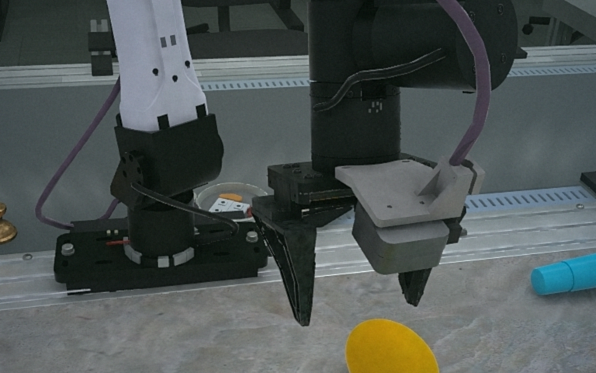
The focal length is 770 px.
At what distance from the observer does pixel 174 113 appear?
2.137ft

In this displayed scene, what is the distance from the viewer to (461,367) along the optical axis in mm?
650

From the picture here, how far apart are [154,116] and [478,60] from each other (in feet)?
1.123

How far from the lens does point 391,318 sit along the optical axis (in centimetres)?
70.2

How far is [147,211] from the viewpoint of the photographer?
27.43 inches

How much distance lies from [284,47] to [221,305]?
1532mm

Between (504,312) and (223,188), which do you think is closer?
(504,312)

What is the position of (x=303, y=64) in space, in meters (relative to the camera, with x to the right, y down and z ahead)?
(0.008, -0.199, 1.265)

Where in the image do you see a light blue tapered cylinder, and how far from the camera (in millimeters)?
(556, 276), 731 millimeters

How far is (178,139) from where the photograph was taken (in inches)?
25.73

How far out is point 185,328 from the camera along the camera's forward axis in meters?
0.677

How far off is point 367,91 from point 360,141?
0.031m

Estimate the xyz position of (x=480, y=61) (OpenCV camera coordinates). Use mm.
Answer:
(86, -59, 365)

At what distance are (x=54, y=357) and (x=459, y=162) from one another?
39.4 centimetres

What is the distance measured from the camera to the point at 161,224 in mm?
703

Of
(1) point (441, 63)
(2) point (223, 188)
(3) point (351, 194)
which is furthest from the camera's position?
(2) point (223, 188)

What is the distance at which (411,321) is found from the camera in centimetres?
70.1

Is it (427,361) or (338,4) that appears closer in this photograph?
(338,4)
